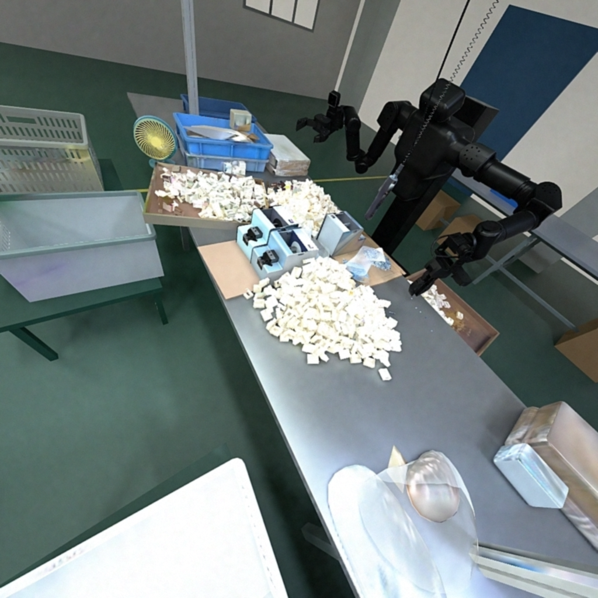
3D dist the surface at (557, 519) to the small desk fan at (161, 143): 190.3 centimeters
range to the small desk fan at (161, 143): 105.6 centimeters
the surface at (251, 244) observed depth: 86.4 centimeters
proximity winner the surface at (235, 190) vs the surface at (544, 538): the surface at (544, 538)
